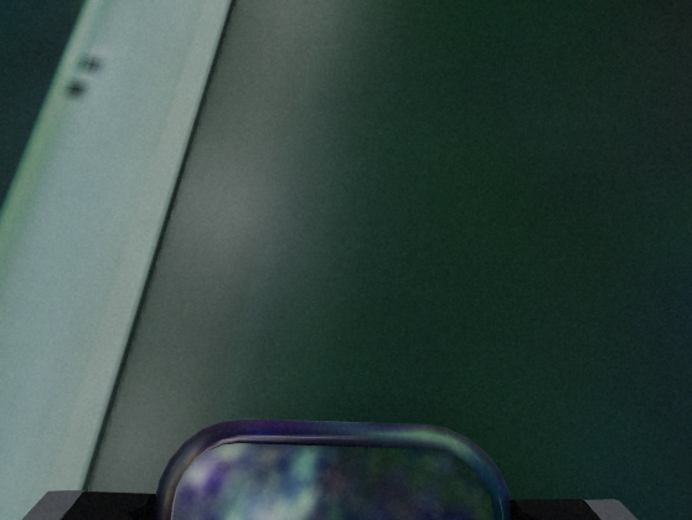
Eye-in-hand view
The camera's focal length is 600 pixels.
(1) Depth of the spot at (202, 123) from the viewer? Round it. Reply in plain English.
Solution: Roughly 0.17 m from the viewpoint.
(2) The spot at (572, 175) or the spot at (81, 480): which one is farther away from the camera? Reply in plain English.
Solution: The spot at (572, 175) is more distant.
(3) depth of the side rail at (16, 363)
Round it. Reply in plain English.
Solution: 0.14 m, roughly.
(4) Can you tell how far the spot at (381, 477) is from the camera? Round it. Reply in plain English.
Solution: Its depth is about 0.09 m.
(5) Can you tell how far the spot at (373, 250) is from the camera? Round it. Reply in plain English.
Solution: 0.16 m from the camera.
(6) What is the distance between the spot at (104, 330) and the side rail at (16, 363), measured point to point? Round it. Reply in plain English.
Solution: Roughly 0.02 m in a straight line.
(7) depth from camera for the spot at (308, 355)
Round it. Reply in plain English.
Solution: Its depth is about 0.15 m.
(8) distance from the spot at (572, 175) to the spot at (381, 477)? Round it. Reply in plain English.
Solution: The distance is about 0.11 m.
